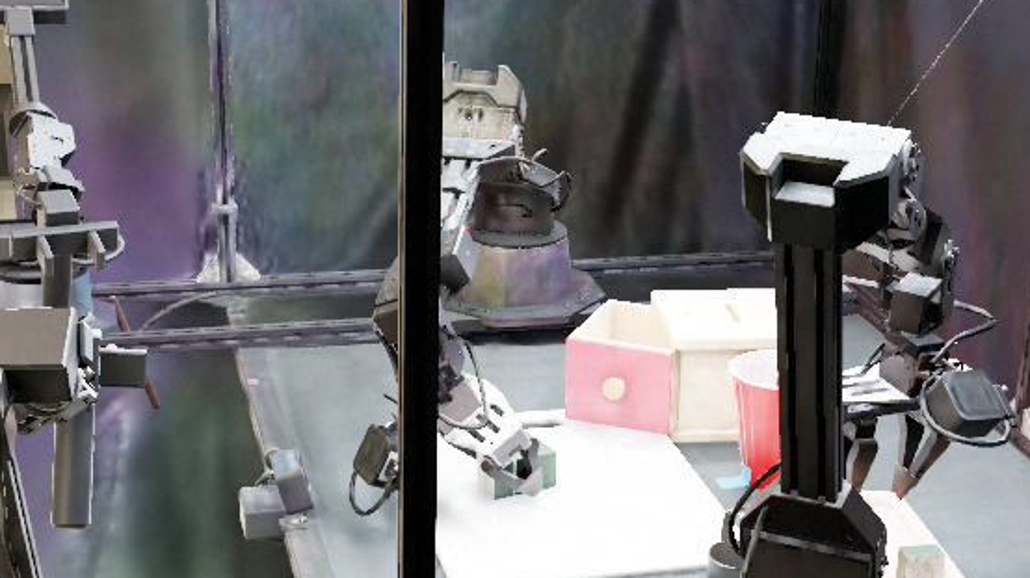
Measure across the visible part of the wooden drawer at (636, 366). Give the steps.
Physical span ≈ 11.4 cm
Edges: (567, 362), (678, 369)
Apparent span = sqrt((678 - 567)^2 + (369 - 362)^2) = 111 px
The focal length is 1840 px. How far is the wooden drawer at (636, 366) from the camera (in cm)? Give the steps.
Distance = focal length * physical span / apparent span = 1840 * 11.4 / 111 = 189.0 cm
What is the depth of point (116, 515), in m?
2.297
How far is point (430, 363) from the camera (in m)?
1.027
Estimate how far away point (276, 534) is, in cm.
167.5
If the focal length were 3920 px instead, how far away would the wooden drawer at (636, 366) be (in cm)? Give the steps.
Distance = focal length * physical span / apparent span = 3920 * 11.4 / 111 = 402.6 cm
